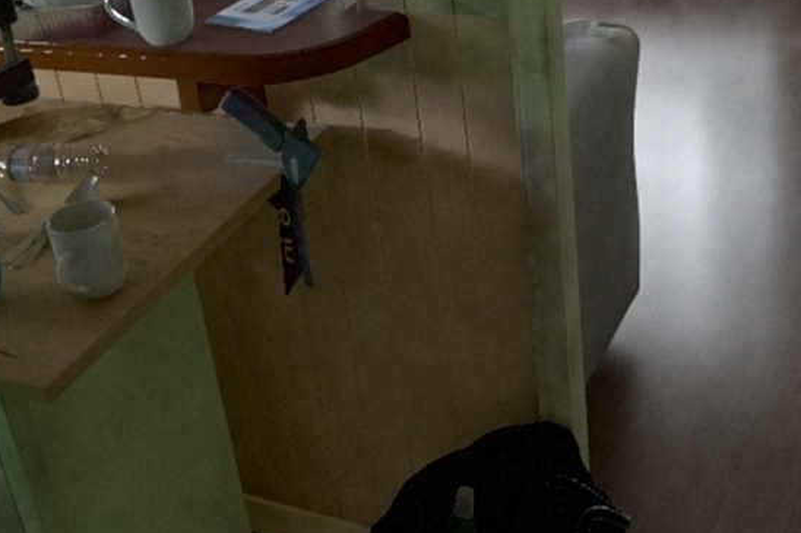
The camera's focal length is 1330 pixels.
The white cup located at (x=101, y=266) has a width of 0.08 m.
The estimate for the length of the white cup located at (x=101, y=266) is 0.12 m.
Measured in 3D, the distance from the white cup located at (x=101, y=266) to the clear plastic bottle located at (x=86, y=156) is 0.32 m.
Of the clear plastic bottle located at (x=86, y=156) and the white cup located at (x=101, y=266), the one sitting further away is the clear plastic bottle.
